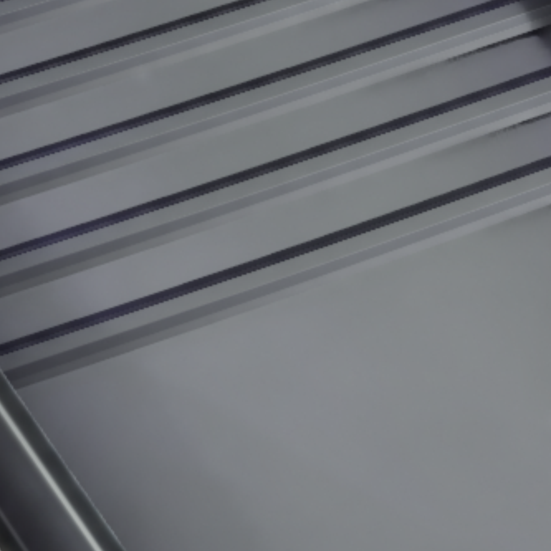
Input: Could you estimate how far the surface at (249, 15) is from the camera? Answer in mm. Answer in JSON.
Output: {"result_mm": 548}
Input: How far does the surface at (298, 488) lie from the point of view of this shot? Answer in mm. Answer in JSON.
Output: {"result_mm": 478}
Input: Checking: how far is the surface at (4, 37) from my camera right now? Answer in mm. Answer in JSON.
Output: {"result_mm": 544}
